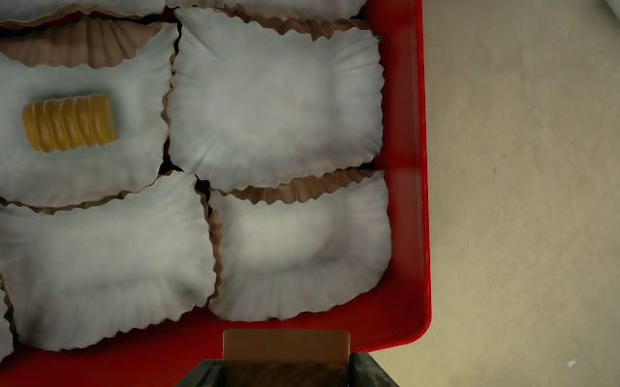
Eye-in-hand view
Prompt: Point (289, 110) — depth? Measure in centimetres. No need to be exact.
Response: 22

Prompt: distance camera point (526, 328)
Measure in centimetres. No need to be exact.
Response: 29

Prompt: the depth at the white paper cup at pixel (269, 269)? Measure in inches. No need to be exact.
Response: 10

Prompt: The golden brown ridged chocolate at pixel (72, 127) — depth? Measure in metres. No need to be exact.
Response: 0.19

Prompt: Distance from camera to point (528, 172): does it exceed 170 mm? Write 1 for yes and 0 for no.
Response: 1

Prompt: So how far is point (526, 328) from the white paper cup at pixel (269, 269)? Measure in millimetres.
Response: 156

